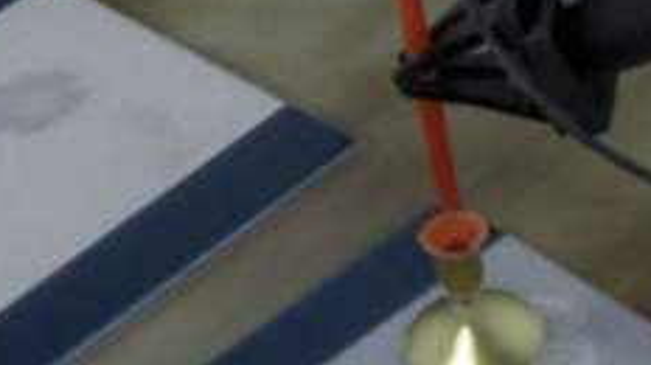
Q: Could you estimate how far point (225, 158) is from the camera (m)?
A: 2.48
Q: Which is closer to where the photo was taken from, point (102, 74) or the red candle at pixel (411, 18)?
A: red candle at pixel (411, 18)
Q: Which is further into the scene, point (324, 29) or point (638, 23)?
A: point (324, 29)
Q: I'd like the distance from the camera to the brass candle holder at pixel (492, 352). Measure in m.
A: 2.31
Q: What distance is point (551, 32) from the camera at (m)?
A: 2.14
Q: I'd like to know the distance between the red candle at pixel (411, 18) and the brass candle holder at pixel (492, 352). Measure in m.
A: 0.20
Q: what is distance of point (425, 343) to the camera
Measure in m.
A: 2.32
